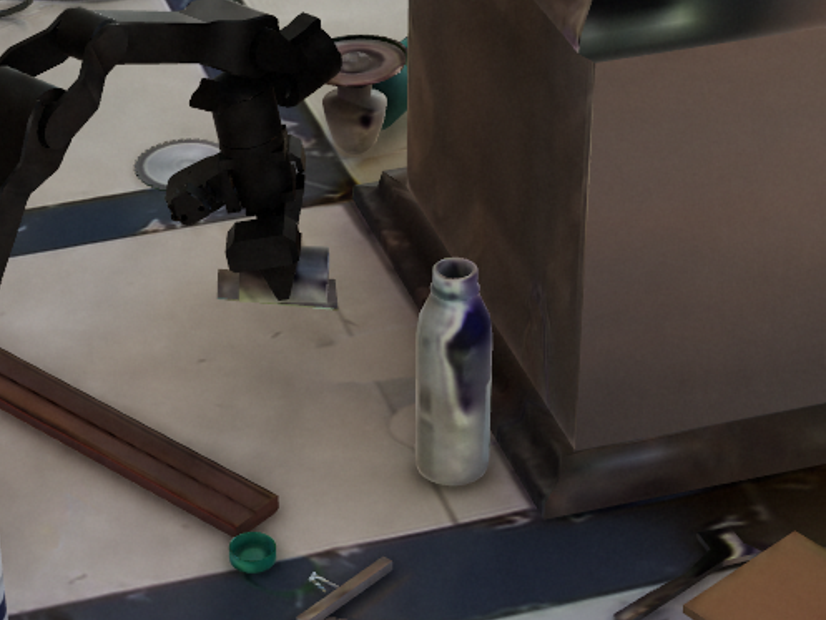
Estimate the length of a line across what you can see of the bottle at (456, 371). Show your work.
Actual size ≈ 6.2 cm
Endpoints: (415, 371), (491, 371)
Apparent size = 491 − 415 = 76 px
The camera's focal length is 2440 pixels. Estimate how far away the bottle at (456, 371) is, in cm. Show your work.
Distance from the camera = focal length × actual size ÷ apparent size = 2440 × 6.2 ÷ 76 = 199.1 cm
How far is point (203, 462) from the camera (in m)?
2.049
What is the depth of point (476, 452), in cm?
202.5
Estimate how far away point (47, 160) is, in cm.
187.6
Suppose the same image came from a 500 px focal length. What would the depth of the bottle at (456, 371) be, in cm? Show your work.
Distance from the camera = focal length × actual size ÷ apparent size = 500 × 6.2 ÷ 76 = 40.8 cm
